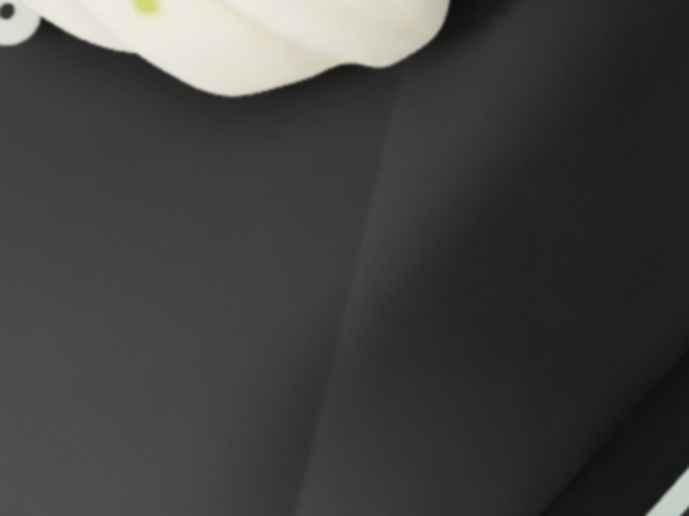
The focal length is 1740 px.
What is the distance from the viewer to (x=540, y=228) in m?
0.158

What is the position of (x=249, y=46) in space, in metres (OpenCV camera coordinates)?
(-0.008, -0.017, 0.141)

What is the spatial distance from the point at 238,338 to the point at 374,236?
0.016 metres

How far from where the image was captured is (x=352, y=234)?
0.520 ft

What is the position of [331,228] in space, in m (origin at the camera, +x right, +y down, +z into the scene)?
(-0.001, -0.003, 0.158)

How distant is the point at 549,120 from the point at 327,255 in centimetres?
2.4

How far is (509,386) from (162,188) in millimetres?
36

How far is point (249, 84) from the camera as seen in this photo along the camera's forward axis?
147mm

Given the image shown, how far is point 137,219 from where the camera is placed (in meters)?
0.159

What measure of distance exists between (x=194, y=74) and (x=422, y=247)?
0.091 feet

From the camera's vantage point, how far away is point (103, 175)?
15.9 cm

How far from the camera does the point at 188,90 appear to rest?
160 millimetres

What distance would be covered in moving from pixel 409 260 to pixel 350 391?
0.043 ft

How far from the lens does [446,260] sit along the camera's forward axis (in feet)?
0.518

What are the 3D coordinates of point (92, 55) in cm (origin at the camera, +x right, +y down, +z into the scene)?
(-2.3, -1.9, 16.0)

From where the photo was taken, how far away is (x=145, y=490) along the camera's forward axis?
0.516 ft

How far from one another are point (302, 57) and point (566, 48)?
28 mm

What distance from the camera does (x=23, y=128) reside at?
6.29 inches
